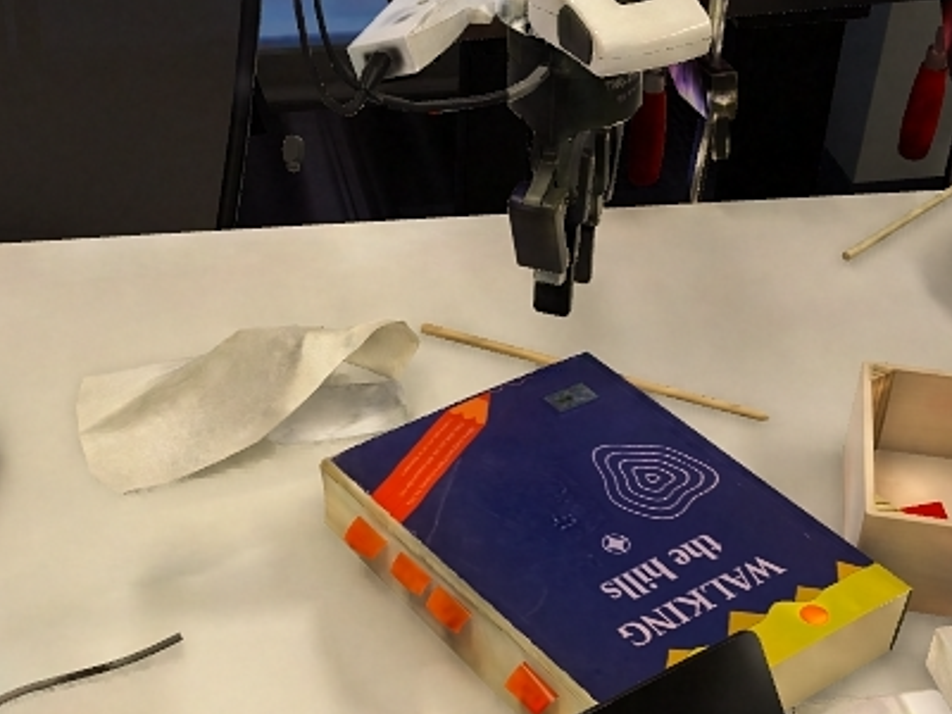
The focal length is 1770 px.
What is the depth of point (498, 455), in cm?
93.5
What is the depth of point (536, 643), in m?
0.825
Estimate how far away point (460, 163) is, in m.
2.261
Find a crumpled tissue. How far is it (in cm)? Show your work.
Position in the image: (117, 427)
Endpoints: (78, 435), (414, 355)
Size in the image = sqrt((414 - 78)^2 + (435 - 355)^2) = 345 px
Actual size ≈ 19.7 cm
Distance from the camera = focal length * actual size / size in the image = 1770 * 19.7 / 345 = 101.1 cm
